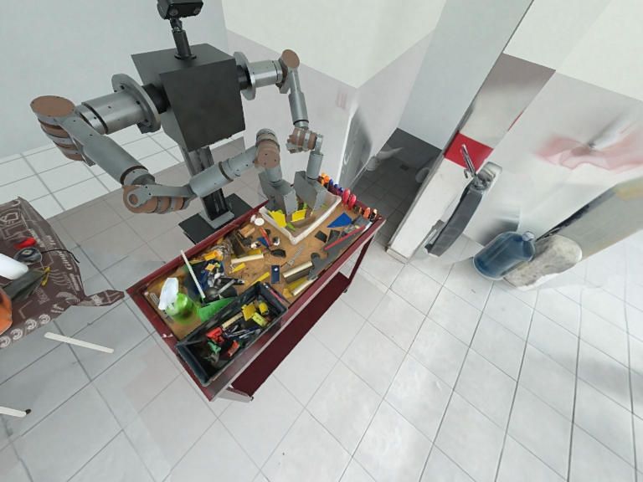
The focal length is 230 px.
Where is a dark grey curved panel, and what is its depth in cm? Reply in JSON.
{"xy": [465, 217], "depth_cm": 145.2}
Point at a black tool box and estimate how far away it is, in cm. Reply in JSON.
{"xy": [206, 371], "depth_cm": 69.0}
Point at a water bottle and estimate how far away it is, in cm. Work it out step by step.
Position in the image: (513, 256)
Opposite edges: (496, 237), (516, 268)
Span in the image = √((516 − 496)² + (268 − 237)²) = 37 px
Physical span ≈ 29.1 cm
Depth = focal length × physical span ÷ span in the image = 230 × 29.1 ÷ 37 = 180.9 cm
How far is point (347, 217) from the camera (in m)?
1.197
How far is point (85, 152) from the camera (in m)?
0.587
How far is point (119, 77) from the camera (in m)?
0.723
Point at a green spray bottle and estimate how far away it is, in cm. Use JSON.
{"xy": [181, 315], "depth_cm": 74.2}
